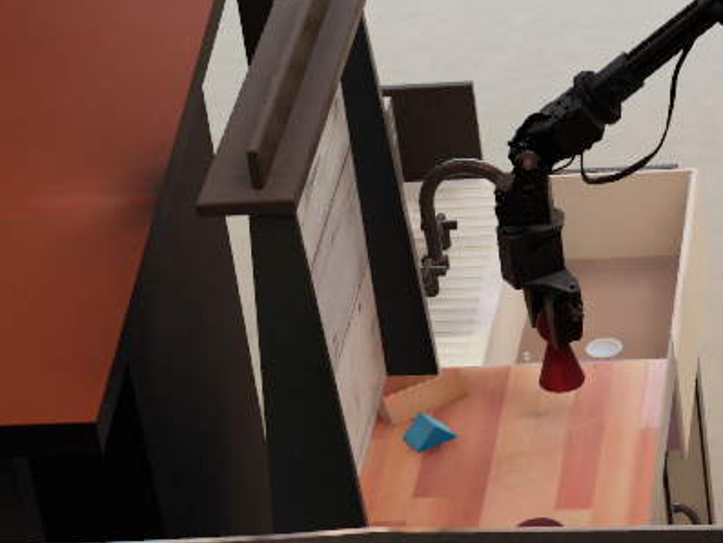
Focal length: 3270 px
Which is at less depth: the surface at (255, 20) or the long plain block at (441, 387)?
the long plain block at (441, 387)
How far off is the surface at (538, 163) from whoever took this picture? (Unit: feet)
8.5 feet
Give an estimate of the distance between the surface at (255, 20) and the surface at (538, 163). (Unit: feet)
3.3 feet
